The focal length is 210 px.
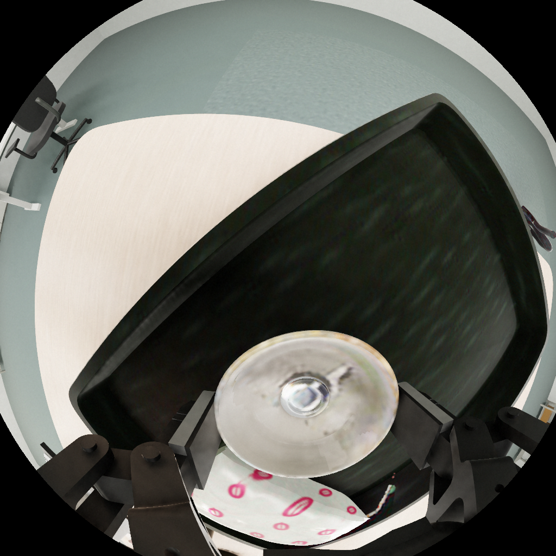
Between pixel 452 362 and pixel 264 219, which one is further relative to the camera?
pixel 452 362

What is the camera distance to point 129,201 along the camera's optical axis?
0.132m

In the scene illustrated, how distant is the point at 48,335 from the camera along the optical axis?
0.431 feet

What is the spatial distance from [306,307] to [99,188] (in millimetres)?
203

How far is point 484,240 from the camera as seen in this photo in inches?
4.79

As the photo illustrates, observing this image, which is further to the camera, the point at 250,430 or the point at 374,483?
the point at 374,483

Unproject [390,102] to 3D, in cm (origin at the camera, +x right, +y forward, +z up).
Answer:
(85.5, 106.2, 133.2)

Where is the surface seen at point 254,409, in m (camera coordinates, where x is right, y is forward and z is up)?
(-0.011, 0.085, -0.061)

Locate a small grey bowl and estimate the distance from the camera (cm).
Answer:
[278, 390], 9.0 cm

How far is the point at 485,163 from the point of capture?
0.291ft

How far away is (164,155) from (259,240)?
0.361 feet

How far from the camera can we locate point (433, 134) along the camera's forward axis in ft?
0.375

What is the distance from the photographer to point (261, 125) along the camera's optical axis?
0.132 meters

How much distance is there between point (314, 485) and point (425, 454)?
0.411 ft

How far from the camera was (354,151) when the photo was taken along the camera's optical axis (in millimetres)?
85

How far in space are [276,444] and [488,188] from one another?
22.9cm

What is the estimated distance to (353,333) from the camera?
0.400 ft
